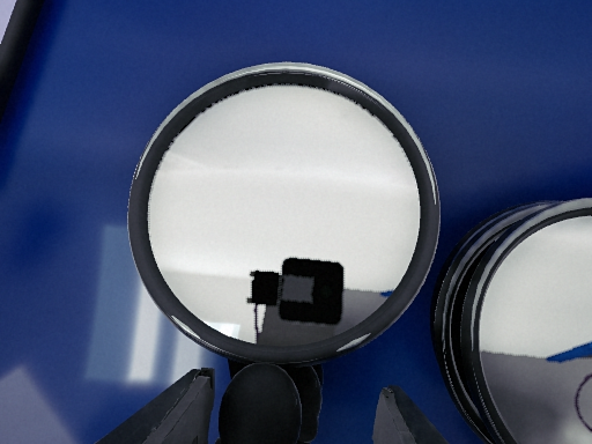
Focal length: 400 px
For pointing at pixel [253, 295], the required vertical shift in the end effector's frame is up.
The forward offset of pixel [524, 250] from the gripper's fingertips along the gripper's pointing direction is 1.3 inches.
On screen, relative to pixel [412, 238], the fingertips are lower.
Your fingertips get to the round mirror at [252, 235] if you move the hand 0.5 inches to the left, 1.3 inches up and 0.8 inches forward.
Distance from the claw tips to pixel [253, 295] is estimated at 1.0 inches.
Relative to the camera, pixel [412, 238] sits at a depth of 4.0 inches.
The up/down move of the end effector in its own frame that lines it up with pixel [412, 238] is 1.2 inches up.
